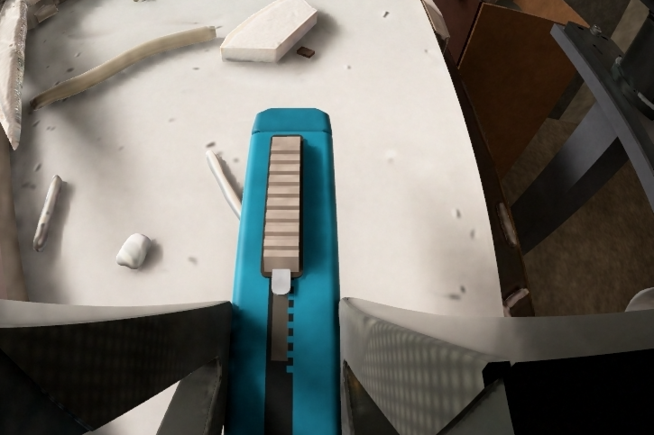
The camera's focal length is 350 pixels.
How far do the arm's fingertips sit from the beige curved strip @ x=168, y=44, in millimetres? Roughly 171 mm.
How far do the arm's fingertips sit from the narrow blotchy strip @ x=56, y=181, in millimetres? Roughly 121 mm.
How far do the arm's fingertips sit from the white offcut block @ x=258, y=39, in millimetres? Roughly 153 mm.
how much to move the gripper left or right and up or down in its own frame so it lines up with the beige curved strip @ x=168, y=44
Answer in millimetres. 75 mm left and 97 mm up.
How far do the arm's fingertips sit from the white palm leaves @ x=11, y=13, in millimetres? Roughly 274 mm.
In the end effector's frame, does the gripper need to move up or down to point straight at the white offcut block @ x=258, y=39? Up.
